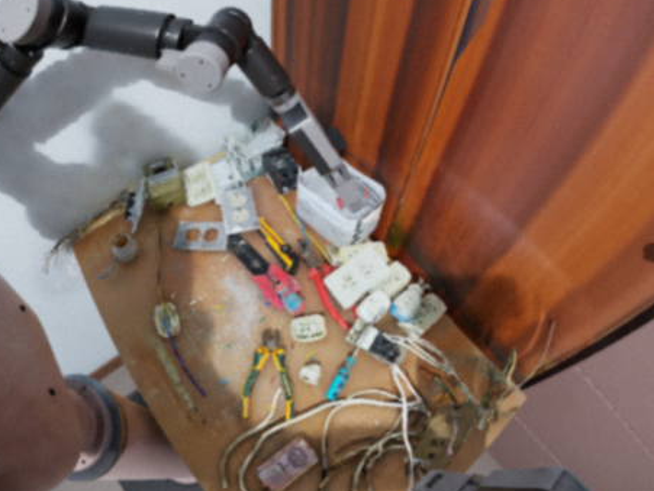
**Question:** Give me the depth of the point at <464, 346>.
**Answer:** I'd estimate 651 mm.

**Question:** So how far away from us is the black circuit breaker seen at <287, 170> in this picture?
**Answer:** It's about 782 mm away.

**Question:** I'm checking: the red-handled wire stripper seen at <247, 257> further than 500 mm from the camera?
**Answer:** Yes.

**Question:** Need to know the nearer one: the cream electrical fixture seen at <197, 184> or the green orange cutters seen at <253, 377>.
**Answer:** I'd say the green orange cutters.

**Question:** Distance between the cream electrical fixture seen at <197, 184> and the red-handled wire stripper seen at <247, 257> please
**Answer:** approx 218 mm

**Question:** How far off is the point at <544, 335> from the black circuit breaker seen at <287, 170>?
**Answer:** 595 mm or so.

